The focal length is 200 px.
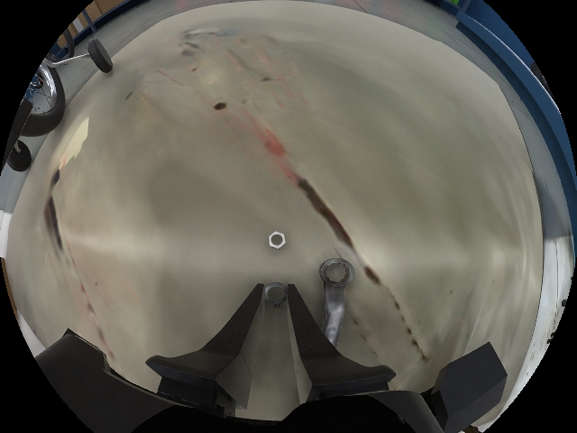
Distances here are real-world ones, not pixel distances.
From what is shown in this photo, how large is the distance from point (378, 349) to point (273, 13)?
1.913ft

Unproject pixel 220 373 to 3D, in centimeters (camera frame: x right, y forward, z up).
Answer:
(-2.1, 4.7, -4.9)

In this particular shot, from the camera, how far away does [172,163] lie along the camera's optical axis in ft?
0.540

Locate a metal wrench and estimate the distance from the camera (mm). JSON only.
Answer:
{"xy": [329, 327], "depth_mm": 107}

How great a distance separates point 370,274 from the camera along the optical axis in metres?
0.130

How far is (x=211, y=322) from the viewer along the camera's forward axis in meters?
0.120

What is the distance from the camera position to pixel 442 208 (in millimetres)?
151

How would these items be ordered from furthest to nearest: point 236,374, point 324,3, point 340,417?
point 324,3 → point 236,374 → point 340,417

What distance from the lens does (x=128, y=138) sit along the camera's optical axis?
178mm

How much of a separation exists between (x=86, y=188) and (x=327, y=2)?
71.5cm

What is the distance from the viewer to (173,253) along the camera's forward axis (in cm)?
13.3

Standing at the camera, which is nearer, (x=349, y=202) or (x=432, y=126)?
(x=349, y=202)

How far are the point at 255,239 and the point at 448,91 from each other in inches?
14.91

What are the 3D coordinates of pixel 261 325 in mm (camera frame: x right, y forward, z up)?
(-16, 101, -61)

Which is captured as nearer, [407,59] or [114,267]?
[114,267]

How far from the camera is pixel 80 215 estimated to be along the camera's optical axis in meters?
0.146

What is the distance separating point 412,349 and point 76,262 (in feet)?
1.127

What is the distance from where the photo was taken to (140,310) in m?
0.121

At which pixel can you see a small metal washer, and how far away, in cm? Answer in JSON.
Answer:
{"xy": [268, 287], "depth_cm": 11.7}
